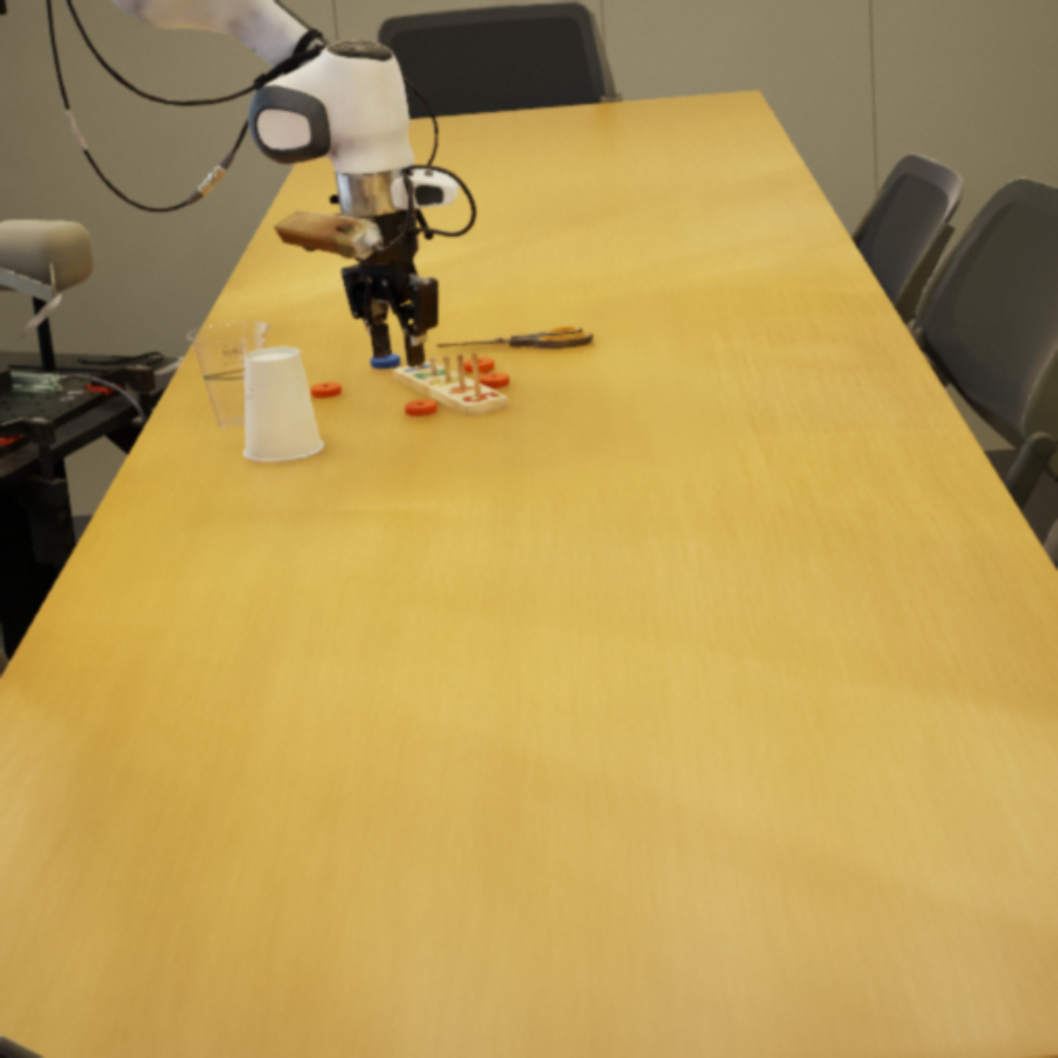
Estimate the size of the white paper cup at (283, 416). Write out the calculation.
Physical size ~ 13.1 cm
Opposite edges: (283, 347), (283, 461)
Size in pixels = 461 - 347 = 114 px
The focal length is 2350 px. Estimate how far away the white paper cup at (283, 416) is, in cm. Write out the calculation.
Depth = focal length * physical size / size in pixels = 2350 * 13.1 / 114 = 270.0 cm
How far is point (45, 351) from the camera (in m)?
3.18
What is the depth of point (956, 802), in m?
1.62
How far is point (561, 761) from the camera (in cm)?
173.6
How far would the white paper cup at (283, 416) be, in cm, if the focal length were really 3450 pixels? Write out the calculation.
Depth = focal length * physical size / size in pixels = 3450 * 13.1 / 114 = 396.4 cm
